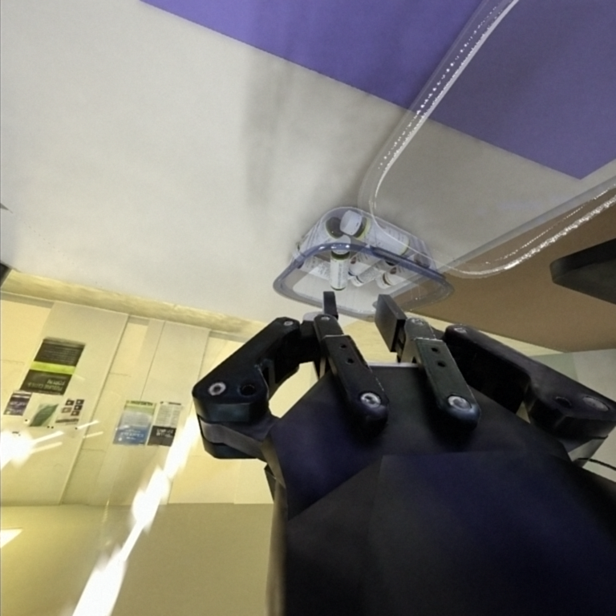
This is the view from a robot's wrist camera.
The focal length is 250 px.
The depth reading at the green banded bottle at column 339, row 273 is 12.2 in.
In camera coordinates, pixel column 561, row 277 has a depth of 11.6 in.
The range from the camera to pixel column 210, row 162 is 8.7 in.
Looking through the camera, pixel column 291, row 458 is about 2.4 in away.
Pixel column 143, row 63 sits 6.2 in from the camera.
